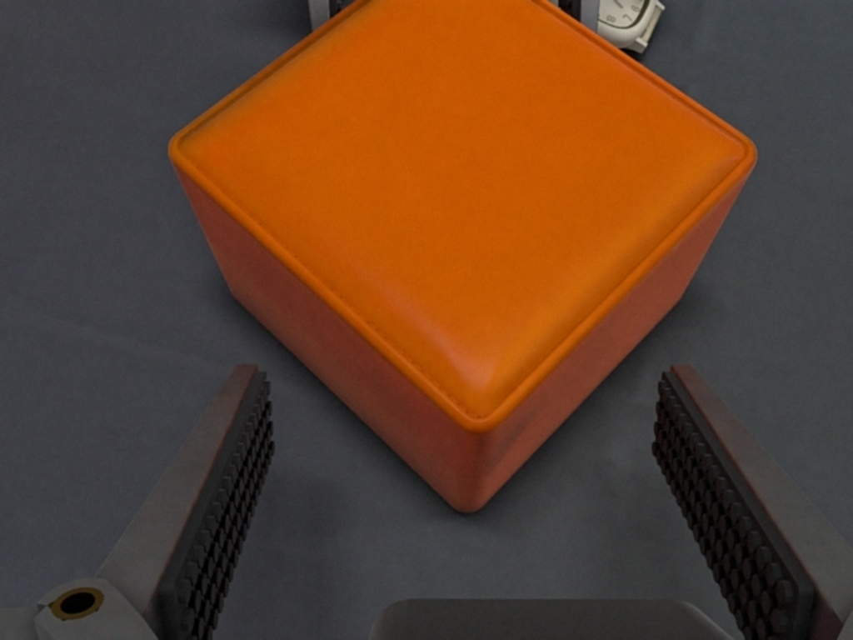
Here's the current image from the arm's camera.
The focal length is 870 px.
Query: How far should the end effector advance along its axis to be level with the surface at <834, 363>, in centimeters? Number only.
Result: 5.6
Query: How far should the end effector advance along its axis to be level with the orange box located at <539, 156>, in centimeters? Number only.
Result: 1.7
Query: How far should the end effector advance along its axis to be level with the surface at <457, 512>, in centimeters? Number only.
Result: 2.6
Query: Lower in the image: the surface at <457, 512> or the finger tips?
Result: the surface at <457, 512>
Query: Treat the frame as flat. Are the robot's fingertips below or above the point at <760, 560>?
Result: above
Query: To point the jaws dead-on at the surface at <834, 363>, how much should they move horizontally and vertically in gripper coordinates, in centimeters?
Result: right 11.2, then down 1.8
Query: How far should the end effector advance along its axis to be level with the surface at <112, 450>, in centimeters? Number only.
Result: 3.9
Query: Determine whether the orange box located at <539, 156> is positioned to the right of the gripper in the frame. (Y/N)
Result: Y
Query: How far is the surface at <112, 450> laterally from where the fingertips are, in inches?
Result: left 3.8
